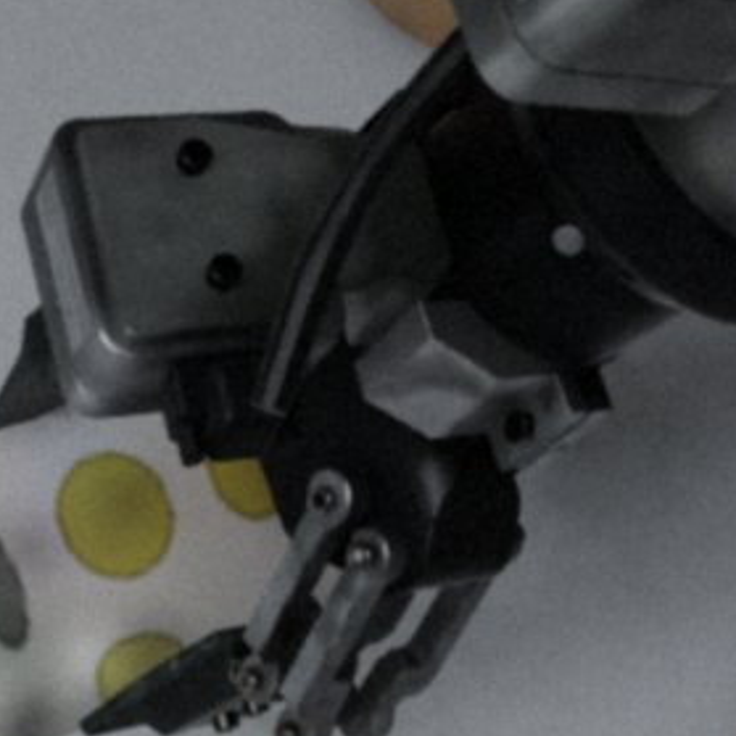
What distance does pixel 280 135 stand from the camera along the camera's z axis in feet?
1.015

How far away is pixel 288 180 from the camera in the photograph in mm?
306

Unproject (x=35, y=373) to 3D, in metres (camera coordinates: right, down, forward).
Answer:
(-0.071, 0.001, 0.416)

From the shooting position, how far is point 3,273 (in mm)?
516

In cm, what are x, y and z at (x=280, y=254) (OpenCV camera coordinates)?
(-1.3, -1.7, 30.0)

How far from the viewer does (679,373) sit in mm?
529

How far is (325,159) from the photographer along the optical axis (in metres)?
0.310

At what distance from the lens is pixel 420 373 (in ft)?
1.029

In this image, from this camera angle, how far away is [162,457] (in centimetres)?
44.2

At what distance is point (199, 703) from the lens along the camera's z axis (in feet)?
1.257

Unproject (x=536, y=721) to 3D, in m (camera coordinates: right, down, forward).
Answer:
(0.042, 0.089, 0.491)

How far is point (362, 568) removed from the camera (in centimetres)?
33.5
